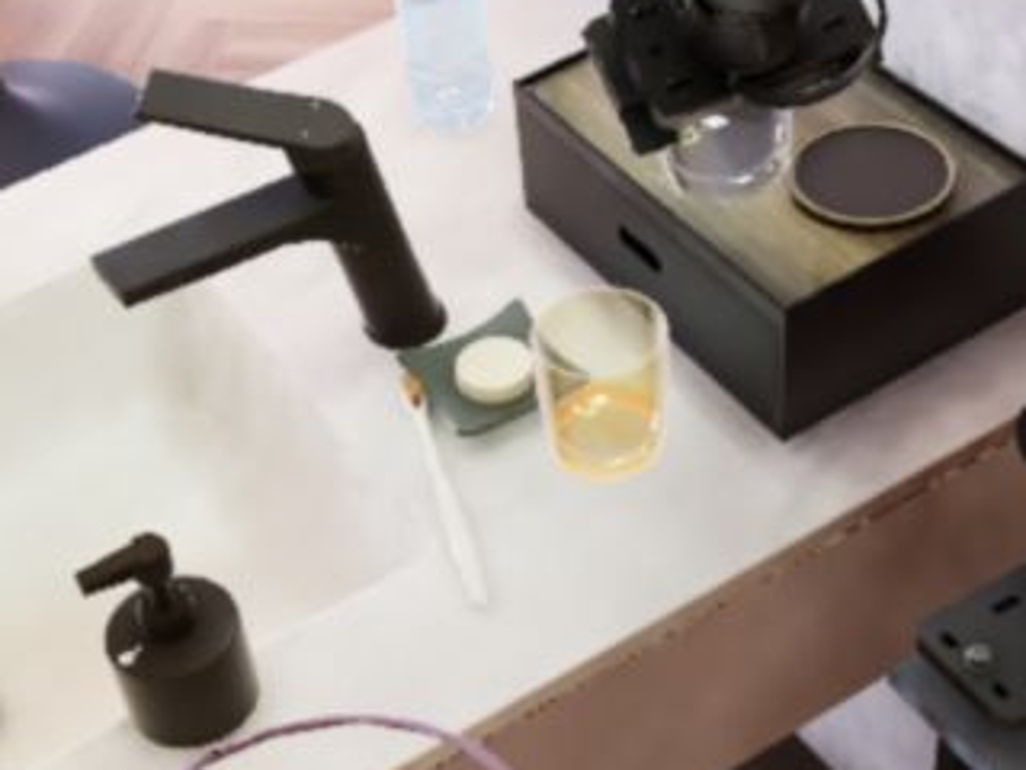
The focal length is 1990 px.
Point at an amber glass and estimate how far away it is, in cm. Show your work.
Pixel: (591, 393)
Edge pixels: (601, 289), (601, 477)
Size in the image = 477 - 289 = 188 px
Physical size ≈ 10.1 cm
Distance = focal length · physical size / size in the image = 1990 · 10.1 / 188 = 106.9 cm
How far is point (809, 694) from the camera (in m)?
1.14
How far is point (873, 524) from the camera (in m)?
1.07
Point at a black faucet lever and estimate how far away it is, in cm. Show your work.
Pixel: (319, 136)
Edge pixels: (144, 81), (358, 149)
Size in the image = √((358 - 144)² + (149 - 81)²) = 225 px
Physical size ≈ 12.1 cm
Distance = focal length · physical size / size in the image = 1990 · 12.1 / 225 = 107.0 cm
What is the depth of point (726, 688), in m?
1.09
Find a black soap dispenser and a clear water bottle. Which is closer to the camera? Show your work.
Black soap dispenser: pixel (213, 665), depth ≈ 95.3 cm
Clear water bottle: pixel (460, 11), depth ≈ 124.1 cm
Depths: 95.3 < 124.1
Closer: black soap dispenser
